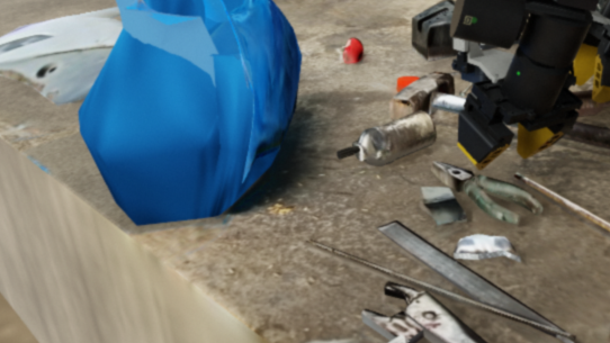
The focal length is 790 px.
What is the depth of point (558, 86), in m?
0.795
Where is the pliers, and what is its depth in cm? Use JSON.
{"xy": [505, 189], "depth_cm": 88.9}
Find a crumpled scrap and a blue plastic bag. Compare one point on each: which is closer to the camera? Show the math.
Crumpled scrap: at (496, 244), depth ≈ 80.4 cm
Blue plastic bag: at (167, 86), depth ≈ 89.4 cm
Comparison: 80.4 < 89.4
Closer to the camera: crumpled scrap
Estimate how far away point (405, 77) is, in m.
1.227
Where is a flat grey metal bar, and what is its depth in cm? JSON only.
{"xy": [438, 262], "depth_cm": 79.9}
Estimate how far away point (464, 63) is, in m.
0.880
